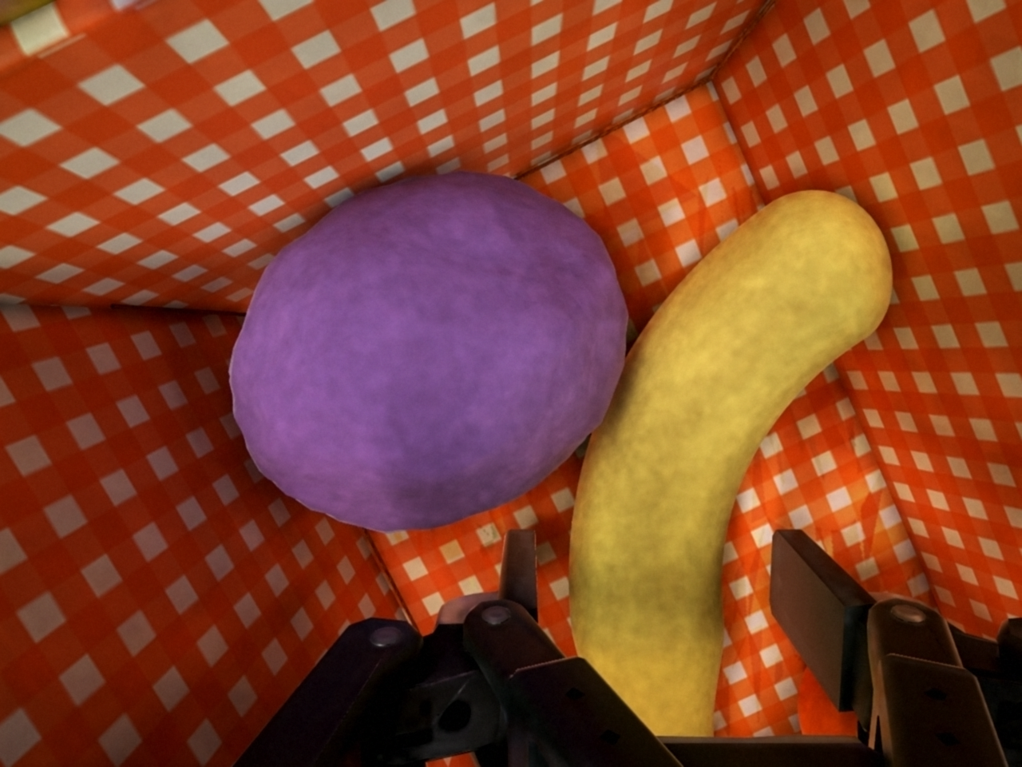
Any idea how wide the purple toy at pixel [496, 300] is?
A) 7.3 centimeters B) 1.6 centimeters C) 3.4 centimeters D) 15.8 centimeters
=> A)
